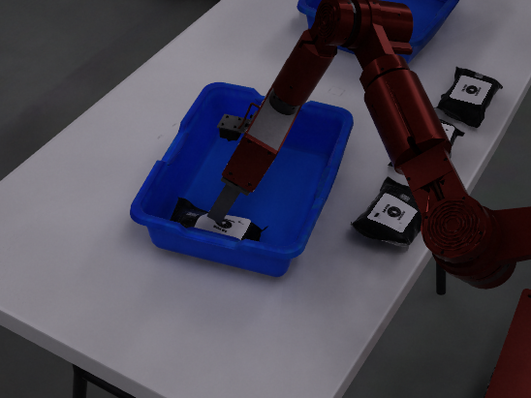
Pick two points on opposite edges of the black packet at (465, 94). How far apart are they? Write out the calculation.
Actual span: about 7.1 cm
Opposite edges: (451, 86), (488, 106)
Span in pixels = sqrt((488 - 451)^2 + (106 - 86)^2) = 42 px
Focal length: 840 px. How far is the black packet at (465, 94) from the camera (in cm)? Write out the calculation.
Depth = focal length * actual span / span in pixels = 840 * 7.1 / 42 = 142.0 cm
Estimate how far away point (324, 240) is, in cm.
117.4
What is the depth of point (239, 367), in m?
1.02
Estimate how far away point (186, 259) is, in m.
1.14
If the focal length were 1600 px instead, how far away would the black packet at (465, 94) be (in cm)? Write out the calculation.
Depth = focal length * actual span / span in pixels = 1600 * 7.1 / 42 = 270.5 cm
